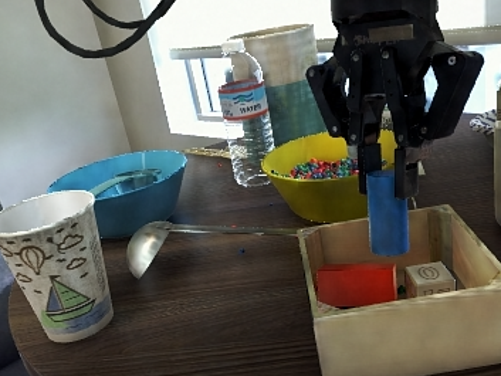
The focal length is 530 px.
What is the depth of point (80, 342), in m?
0.463
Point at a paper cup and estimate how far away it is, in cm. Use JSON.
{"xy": [53, 253], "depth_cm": 42.5}
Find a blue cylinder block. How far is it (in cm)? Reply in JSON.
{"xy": [381, 231], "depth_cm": 39.0}
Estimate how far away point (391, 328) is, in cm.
34.3
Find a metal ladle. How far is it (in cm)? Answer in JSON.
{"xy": [135, 260], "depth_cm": 52.4}
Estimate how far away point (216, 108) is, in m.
2.129
